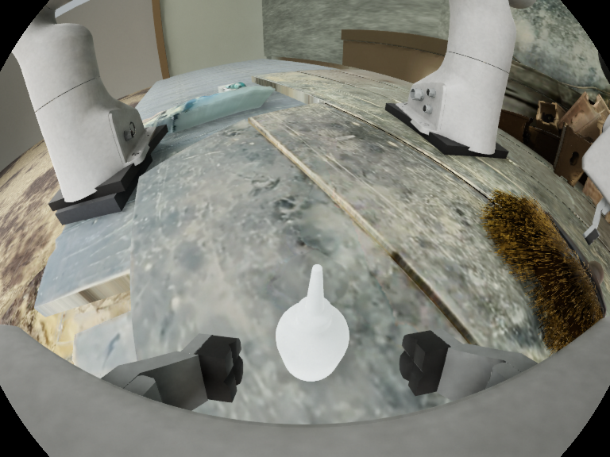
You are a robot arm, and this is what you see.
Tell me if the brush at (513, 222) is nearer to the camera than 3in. Nope.
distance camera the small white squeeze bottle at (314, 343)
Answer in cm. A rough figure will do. ~7cm.
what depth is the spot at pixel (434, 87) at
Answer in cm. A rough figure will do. ~29cm.
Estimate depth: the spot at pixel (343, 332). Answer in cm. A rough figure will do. ~8cm.
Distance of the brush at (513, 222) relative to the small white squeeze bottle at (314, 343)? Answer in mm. ~205mm.
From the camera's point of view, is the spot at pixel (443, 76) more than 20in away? Nope.
